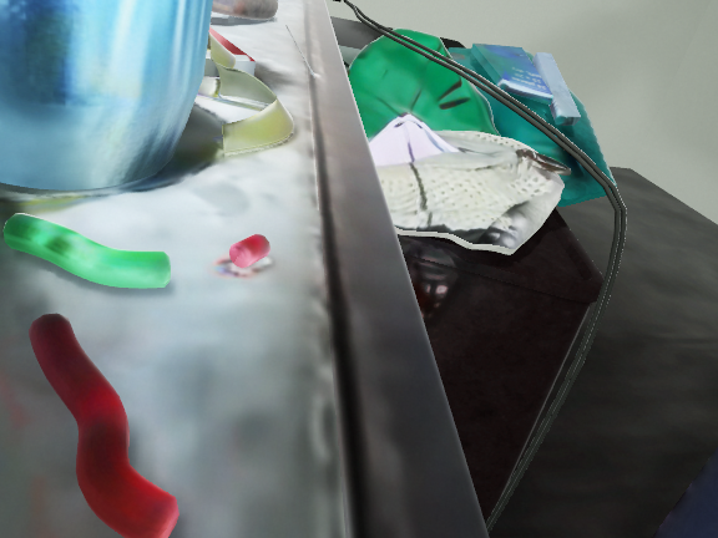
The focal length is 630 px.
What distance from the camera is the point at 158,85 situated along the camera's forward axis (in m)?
0.133

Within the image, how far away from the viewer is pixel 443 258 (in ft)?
2.504

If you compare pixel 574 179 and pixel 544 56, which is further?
pixel 544 56

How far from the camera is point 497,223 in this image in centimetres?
70.3

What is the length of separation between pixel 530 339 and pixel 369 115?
0.343m

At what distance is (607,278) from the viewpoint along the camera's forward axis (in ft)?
1.455

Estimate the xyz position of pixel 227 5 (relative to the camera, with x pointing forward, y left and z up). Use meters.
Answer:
(0.323, 0.069, 0.138)

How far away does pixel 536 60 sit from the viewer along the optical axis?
0.898 m

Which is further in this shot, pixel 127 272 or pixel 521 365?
pixel 521 365

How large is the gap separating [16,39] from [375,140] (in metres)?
0.655

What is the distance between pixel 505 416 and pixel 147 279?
2.628 ft

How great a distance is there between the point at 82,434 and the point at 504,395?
2.648 ft

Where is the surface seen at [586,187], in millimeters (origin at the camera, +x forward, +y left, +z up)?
(783, -275, 99)

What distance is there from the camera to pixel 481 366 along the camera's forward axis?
82.5 centimetres

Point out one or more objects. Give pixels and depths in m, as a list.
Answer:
- wavy red cylinder (100, 482): 0.070 m
- tiny pinkish-red cylinder (249, 248): 0.124 m
- wavy green cylinder (137, 265): 0.108 m
- pale blue-grey packet (569, 110): 0.802 m
- blue packet (519, 67): 0.880 m

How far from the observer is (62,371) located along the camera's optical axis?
8.3cm

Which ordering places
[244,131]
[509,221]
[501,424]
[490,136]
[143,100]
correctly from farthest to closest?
[501,424] > [490,136] > [509,221] > [244,131] > [143,100]

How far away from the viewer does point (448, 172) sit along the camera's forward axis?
28.75 inches
